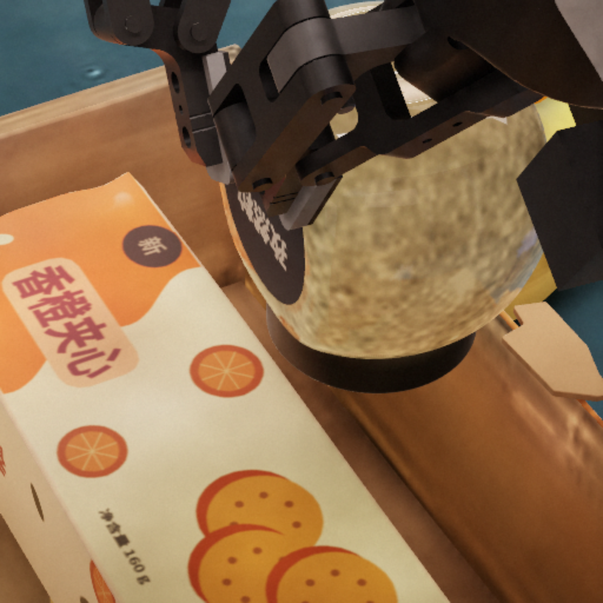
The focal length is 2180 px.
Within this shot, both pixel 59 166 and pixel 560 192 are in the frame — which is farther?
pixel 59 166

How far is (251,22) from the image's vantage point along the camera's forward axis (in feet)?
3.35

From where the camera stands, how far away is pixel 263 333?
2.820 ft

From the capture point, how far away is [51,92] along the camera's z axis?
3.214 ft

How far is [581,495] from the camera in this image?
696mm

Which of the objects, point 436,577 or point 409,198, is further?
point 436,577

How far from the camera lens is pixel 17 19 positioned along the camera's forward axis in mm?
1021

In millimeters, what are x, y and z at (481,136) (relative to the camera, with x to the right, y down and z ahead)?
(49, -45, 589)

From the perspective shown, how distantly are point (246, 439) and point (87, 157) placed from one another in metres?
0.17

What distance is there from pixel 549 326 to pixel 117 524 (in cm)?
15.9

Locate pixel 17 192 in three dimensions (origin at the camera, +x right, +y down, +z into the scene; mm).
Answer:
(-104, -40, 795)

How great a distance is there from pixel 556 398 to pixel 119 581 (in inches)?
6.21

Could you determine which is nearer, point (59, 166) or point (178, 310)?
point (178, 310)

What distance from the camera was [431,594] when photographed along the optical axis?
24.60 inches

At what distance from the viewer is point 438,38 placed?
0.48 m

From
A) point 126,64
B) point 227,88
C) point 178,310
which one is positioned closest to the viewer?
point 227,88

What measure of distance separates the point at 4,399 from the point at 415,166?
0.17m

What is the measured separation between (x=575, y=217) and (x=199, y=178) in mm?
426

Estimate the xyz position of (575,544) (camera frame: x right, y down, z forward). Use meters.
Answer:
(0.089, 0.079, 0.707)

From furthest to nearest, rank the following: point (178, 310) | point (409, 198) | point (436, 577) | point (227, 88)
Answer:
point (436, 577)
point (178, 310)
point (409, 198)
point (227, 88)

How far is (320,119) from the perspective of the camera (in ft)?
1.63

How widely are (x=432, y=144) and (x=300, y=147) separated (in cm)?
3.5

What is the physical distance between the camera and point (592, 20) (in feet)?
1.36
